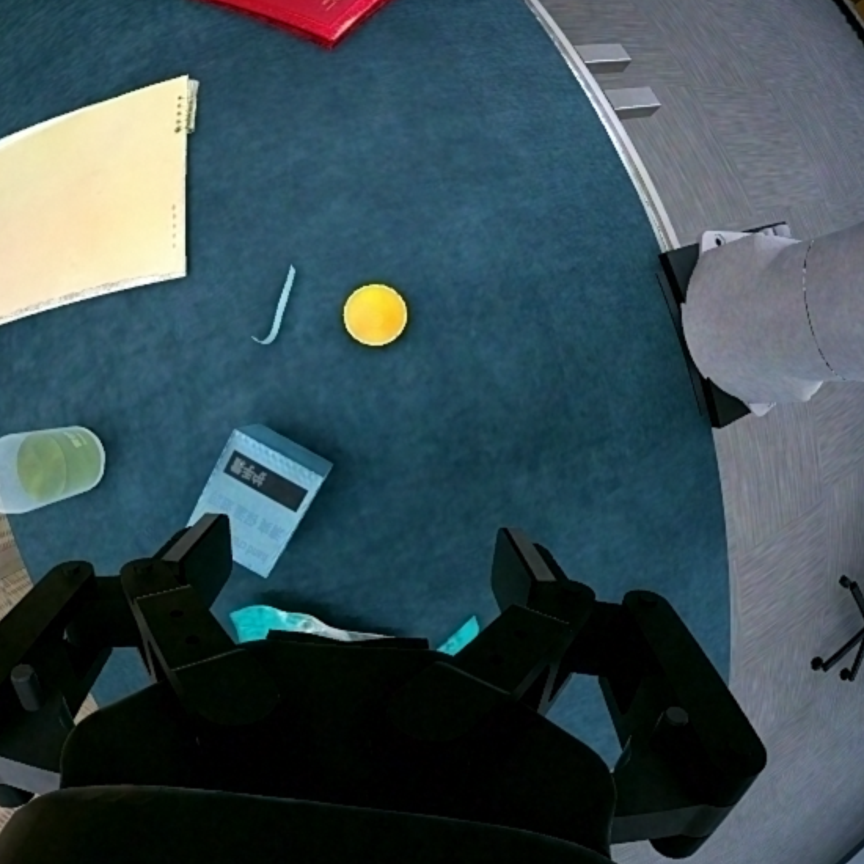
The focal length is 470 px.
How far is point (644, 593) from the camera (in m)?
0.093
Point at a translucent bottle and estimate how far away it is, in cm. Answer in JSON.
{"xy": [66, 464], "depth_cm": 31.8}
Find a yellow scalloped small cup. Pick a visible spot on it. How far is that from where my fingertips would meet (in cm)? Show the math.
Where the fingertips would meet: at (362, 542), depth ≈ 15.1 cm
Yellow scalloped small cup: at (374, 308), depth ≈ 35.9 cm
Forward = object depth − fingertip depth = 35.9 − 15.1 = 20.8 cm
Right of the fingertips ≈ 0.7 cm
Down from the fingertips ≈ -14.6 cm
Total distance = √(forward² + right² + down²) = √(20.8² + 0.7² + (-14.6)²) = 25.4 cm
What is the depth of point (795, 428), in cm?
107.9
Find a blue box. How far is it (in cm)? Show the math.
Location: (258, 511)
Opposite edges: (212, 471), (299, 521)
Size in the image = √((299 − 212)² + (521 − 471)²) = 100 px
Actual size ≈ 7.0 cm
Depth = focal length × actual size ÷ size in the image = 470 × 7.0 ÷ 100 = 32.9 cm
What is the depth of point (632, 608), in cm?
8.9
